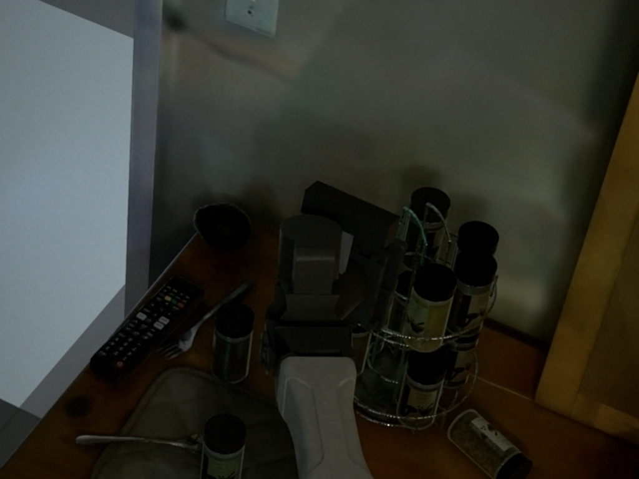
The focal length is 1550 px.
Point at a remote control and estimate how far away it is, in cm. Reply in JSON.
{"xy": [113, 367], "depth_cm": 172.5}
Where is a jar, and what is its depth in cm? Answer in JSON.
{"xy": [420, 322], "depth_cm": 159.5}
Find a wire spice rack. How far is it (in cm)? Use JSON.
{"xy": [384, 395], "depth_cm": 176.1}
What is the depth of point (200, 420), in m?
1.701
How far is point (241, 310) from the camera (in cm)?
171.8
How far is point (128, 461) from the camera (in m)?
1.647
